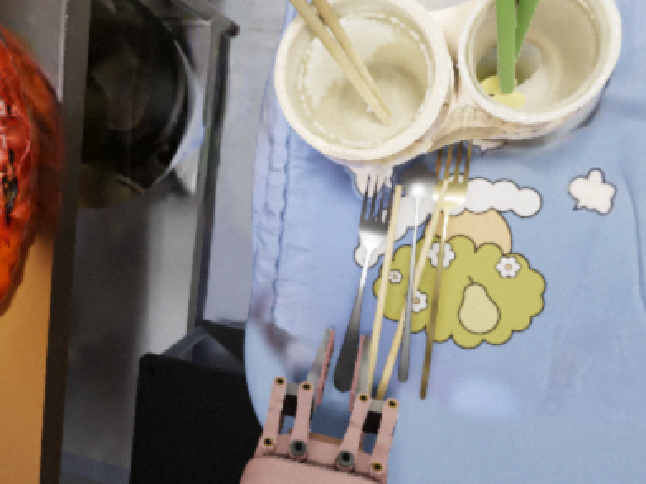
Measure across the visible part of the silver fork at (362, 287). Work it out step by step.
Actual size ≈ 14.8 cm
Edges: (345, 393), (374, 220)
Size in pixels = √((374 − 345)² + (393 − 220)²) = 175 px
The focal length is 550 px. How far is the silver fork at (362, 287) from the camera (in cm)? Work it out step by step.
Distance = focal length × actual size / size in pixels = 550 × 14.8 / 175 = 46.5 cm
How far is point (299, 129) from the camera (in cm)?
28.4
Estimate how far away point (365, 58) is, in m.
0.394
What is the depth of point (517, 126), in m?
0.313
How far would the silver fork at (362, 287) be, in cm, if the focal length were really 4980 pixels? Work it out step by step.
Distance = focal length × actual size / size in pixels = 4980 × 14.8 / 175 = 421.2 cm
